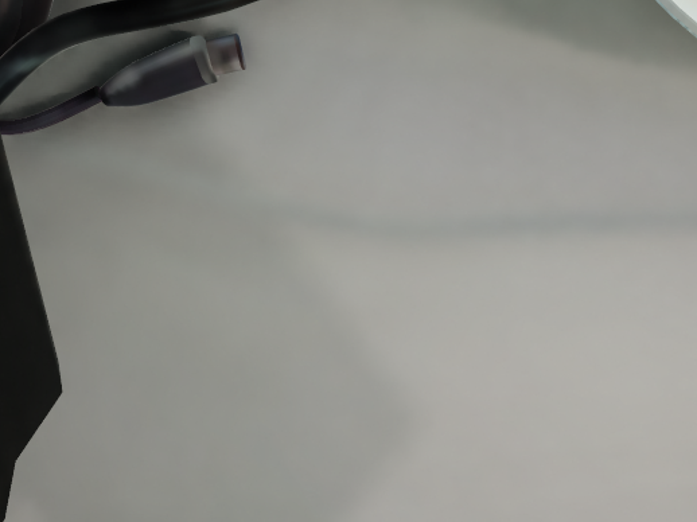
With respect to the fingers, the surface at (501, 450) is located on the right.
The approach depth from the fingertips to the surface at (501, 450) is about 5.1 inches.
